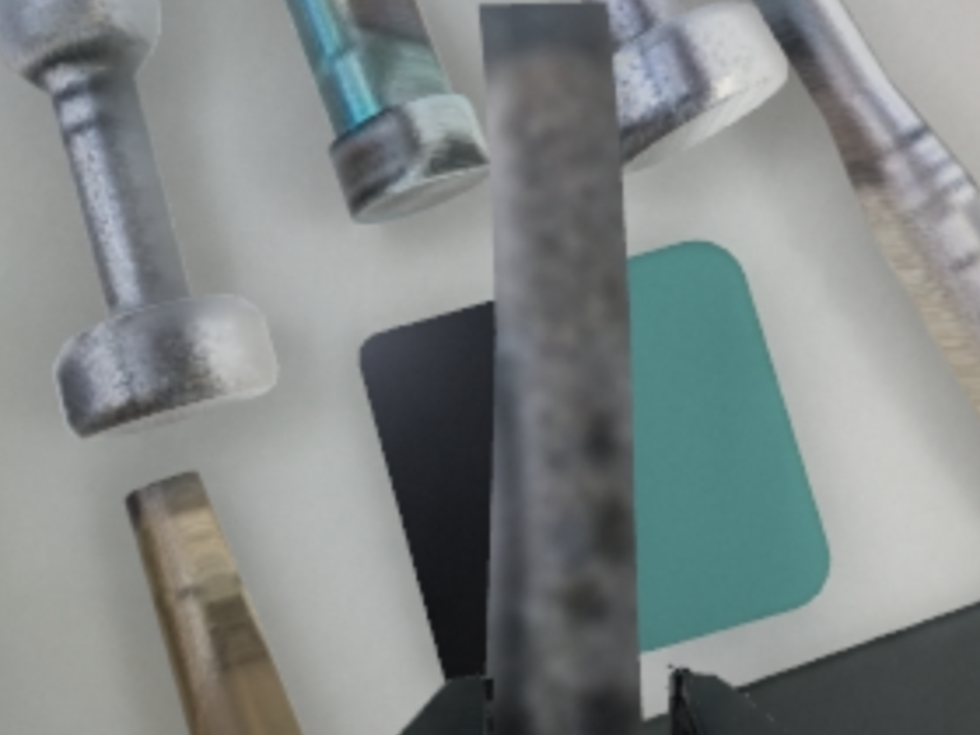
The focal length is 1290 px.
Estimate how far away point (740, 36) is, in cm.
13.9
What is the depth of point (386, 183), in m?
0.142
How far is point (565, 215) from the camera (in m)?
0.091
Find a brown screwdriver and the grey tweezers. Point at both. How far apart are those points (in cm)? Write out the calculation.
Brown screwdriver: pixel (232, 677), depth ~ 14.3 cm
Grey tweezers: pixel (537, 138), depth ~ 9.2 cm
Gap in the image plane ~ 6.4 cm
Depth gap = 14.3 - 9.2 = 5.1 cm
Distance = sqrt(gap in the image plane**2 + depth gap**2) = sqrt(6.4**2 + 5.1**2) = 8.2 cm
